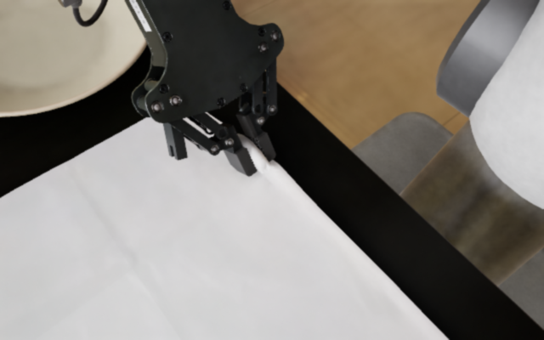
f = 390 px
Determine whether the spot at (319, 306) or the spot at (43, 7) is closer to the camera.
spot at (319, 306)

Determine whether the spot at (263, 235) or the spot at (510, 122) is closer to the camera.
spot at (510, 122)

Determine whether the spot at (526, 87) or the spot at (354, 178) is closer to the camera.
spot at (526, 87)

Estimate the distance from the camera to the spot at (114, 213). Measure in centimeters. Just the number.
23.5

